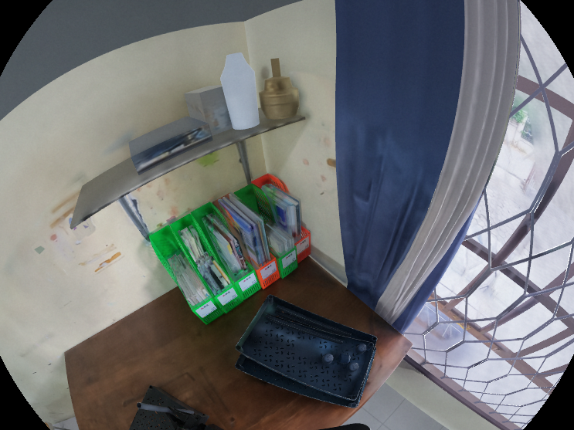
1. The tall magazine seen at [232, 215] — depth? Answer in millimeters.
Approximately 775 mm.
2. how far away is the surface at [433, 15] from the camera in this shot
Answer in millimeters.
Approximately 163 mm.
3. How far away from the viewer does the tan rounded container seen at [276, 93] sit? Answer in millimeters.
Approximately 543 mm.
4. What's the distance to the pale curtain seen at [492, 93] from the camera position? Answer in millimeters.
Approximately 179 mm.
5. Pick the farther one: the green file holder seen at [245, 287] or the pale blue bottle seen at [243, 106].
The green file holder.
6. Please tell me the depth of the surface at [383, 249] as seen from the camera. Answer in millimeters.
Approximately 493 mm.
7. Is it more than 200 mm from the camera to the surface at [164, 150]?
Yes.
